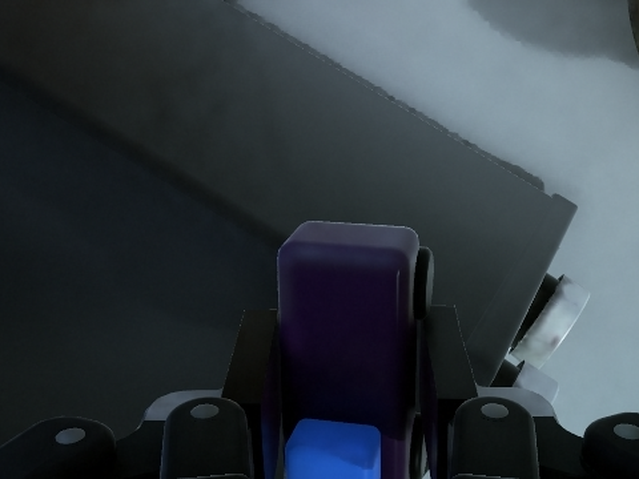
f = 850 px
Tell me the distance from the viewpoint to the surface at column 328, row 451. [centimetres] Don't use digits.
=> fifteen centimetres
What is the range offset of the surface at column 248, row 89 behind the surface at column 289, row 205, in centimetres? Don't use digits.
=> six centimetres
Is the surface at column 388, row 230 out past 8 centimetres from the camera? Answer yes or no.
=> yes
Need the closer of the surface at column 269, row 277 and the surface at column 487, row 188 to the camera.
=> the surface at column 269, row 277
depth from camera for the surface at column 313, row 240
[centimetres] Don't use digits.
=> fifteen centimetres
